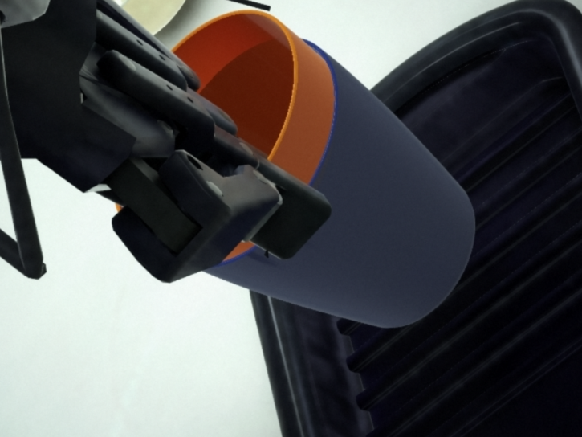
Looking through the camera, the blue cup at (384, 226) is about seven hundred ninety-two millimetres away.
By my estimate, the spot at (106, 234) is one thousand thirty-nine millimetres from the camera.
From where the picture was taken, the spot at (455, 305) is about eight hundred sixty-eight millimetres away.
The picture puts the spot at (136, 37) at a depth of seven hundred twenty-four millimetres.
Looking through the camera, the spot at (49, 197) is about one thousand eighty-one millimetres away.
